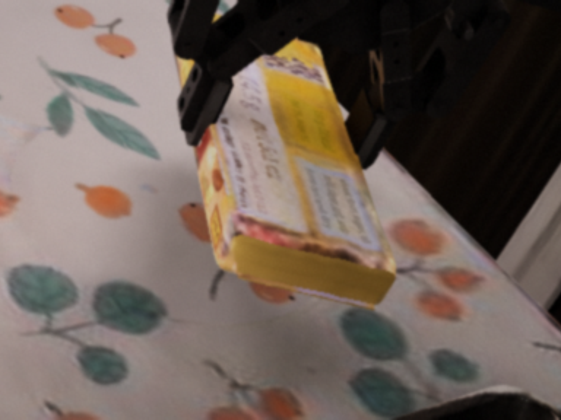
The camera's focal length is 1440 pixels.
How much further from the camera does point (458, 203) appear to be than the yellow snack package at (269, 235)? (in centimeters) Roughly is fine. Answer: Roughly 44 cm
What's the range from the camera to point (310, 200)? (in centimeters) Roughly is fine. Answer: Roughly 60 cm
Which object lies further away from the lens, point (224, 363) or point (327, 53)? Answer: Point (327, 53)
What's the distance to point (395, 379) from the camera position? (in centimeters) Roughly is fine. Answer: Roughly 69 cm
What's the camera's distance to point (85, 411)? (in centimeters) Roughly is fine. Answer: Roughly 59 cm
